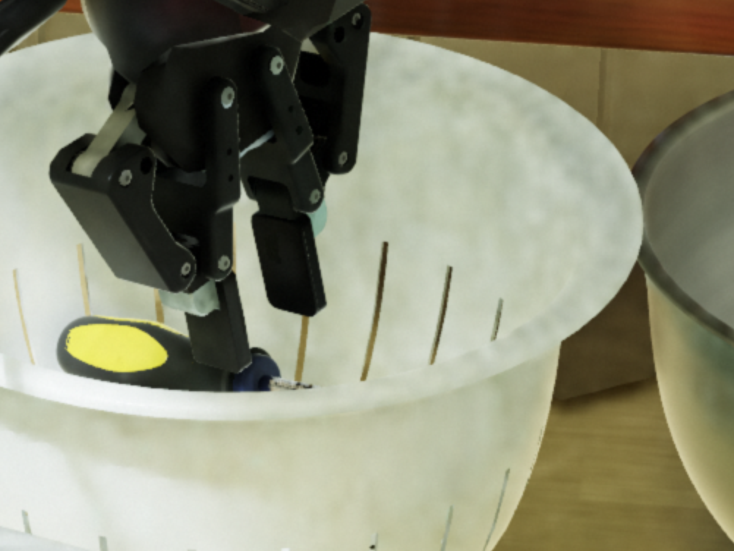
camera to the surface at 151,232 distance pls
In centimeters, please. A rough figure will do.
Answer:
Around 115 cm.
camera to the surface at 605,537 distance pls
In centimeters, please. A rough figure will do.
Answer:
Around 129 cm.
camera to the surface at 648,69 distance pls
In centimeters, please. A rough figure will do.
Answer:
Around 156 cm.
